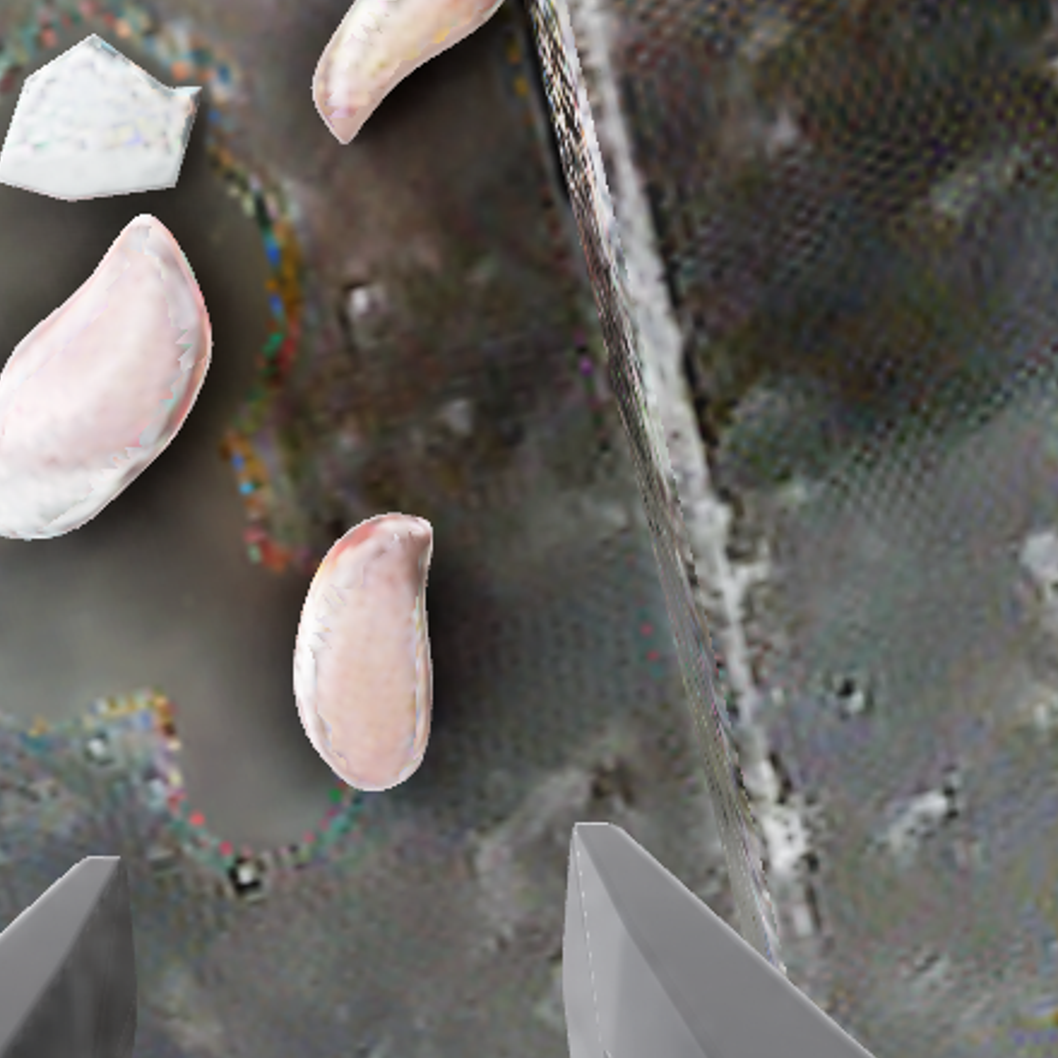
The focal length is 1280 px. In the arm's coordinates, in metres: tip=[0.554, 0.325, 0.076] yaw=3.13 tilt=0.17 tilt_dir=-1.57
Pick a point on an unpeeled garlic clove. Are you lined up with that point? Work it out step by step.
Unpeeled garlic clove: pixel (345, 712)
Where the gripper would land: (353, 699)
Gap right in the image ≈ -0.001 m
Gap up in the image ≈ -0.002 m
Image right, in the arm's axes = (cos(yaw), sin(yaw)) = (cos(3.13), sin(3.13)) = (-1.000, 0.012)
Image up, in the arm's axes = (-sin(yaw), cos(yaw)) = (-0.012, -1.000)
Move = gap right × image right + gap up × image up = -0.001 × (-1.000, 0.012) + (-0.002) × (-0.012, -1.000) = (0.001, 0.002) m
Target = tip + move = (0.554, 0.325) + (0.001, 0.002) = (0.555, 0.327) m
Distance to move = √(0.001² + 0.002²) = 0.002 m
Lined up (within 0.02 m)? 0.002 < 0.02, so yes
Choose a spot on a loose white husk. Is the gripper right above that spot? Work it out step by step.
Loose white husk: pixel (107, 111)
Where the gripper would land: (353, 699)
Gap right in the image ≈ -0.025 m
Gap up in the image ≈ 0.056 m
Image right, in the arm's axes = (cos(yaw), sin(yaw)) = (cos(3.13), sin(3.13)) = (-1.000, 0.012)
Image up, in the arm's axes = (-sin(yaw), cos(yaw)) = (-0.012, -1.000)
Move = gap right × image right + gap up × image up = -0.025 × (-1.000, 0.012) + 0.056 × (-0.012, -1.000) = (0.024, -0.056) m
Target = tip + move = (0.554, 0.325) + (0.024, -0.056) = (0.578, 0.269) m
Distance to move = √(0.024² + (-0.056)²) = 0.061 m
Lined up (within 0.02 m)? 0.061 ≥ 0.02, so no
